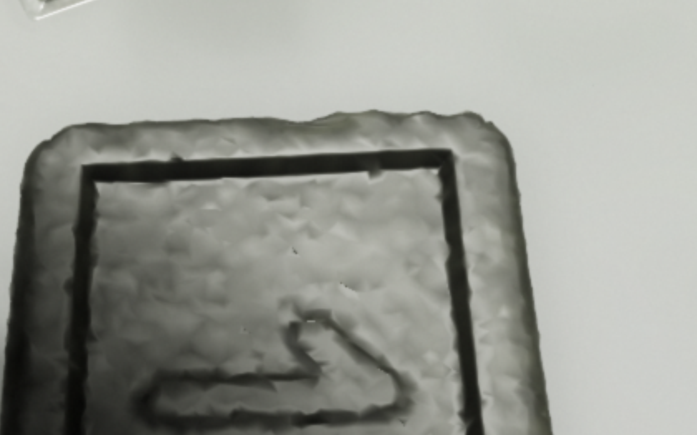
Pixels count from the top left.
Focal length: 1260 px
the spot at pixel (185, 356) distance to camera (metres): 0.12
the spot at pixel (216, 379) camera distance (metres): 0.11
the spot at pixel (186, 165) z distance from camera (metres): 0.13
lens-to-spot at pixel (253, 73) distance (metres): 0.17
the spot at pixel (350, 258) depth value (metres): 0.12
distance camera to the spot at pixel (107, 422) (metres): 0.11
